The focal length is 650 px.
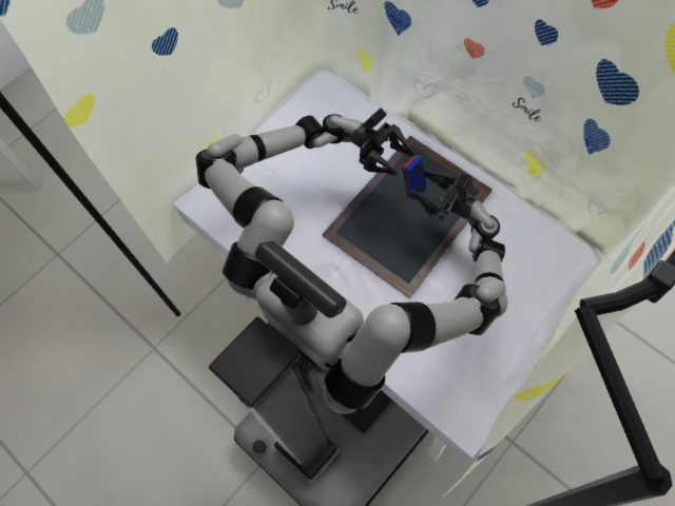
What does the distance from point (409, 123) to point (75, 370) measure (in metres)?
1.527

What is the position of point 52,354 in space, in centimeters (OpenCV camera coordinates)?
(-108.0, 38.5, 247.9)

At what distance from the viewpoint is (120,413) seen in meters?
2.367

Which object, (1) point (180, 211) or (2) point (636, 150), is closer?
(2) point (636, 150)

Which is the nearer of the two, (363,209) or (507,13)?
(507,13)

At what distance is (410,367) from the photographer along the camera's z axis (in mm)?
1624

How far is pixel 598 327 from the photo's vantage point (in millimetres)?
465

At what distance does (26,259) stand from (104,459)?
89.9 cm

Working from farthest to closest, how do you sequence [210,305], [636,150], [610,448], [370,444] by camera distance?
1. [210,305]
2. [610,448]
3. [370,444]
4. [636,150]

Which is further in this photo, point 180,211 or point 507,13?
point 180,211

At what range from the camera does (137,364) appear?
2443 millimetres

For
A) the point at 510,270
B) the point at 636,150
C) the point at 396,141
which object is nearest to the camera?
the point at 636,150

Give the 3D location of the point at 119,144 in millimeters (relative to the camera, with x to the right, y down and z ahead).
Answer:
(-524, -260, 1575)

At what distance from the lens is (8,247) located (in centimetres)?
268.7

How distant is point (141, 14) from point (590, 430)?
1.903 m

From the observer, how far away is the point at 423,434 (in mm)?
2174

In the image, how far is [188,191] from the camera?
75.14 inches

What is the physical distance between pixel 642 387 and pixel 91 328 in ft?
6.681

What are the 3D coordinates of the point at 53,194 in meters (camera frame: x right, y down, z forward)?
(-1.208, -0.249, 2.783)

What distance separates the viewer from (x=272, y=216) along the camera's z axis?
121.0 centimetres

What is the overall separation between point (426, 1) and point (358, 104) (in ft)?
1.485

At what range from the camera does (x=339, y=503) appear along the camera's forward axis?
79.22 inches

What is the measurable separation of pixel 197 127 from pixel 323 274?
51.8 centimetres
